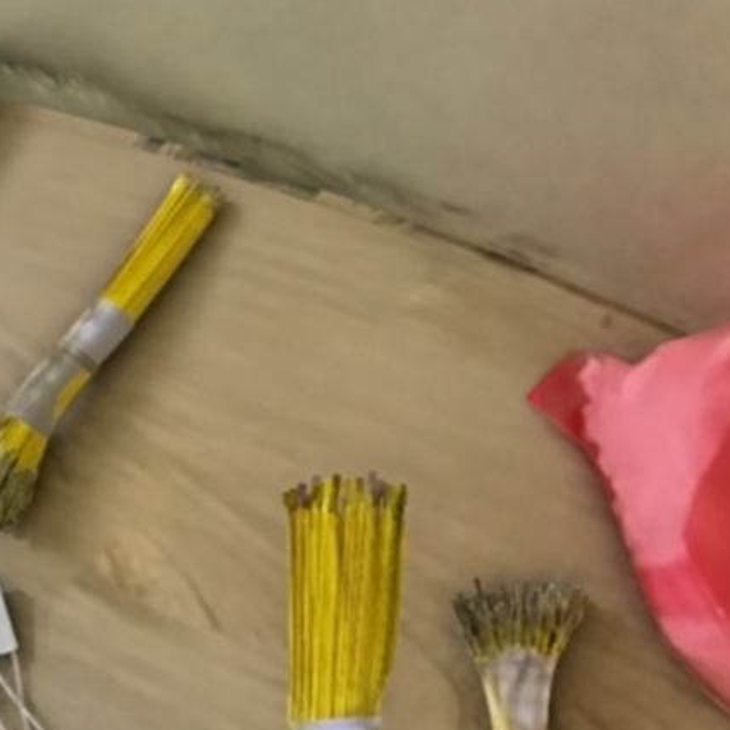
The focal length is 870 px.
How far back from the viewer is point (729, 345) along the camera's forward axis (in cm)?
24.9

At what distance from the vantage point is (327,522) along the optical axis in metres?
0.203

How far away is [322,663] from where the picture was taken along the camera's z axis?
0.610ft

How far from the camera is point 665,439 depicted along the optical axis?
0.256 metres

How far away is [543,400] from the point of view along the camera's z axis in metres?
0.294

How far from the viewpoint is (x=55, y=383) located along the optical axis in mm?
274

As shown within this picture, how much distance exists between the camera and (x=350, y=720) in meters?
0.178

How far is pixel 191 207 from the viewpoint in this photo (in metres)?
0.310
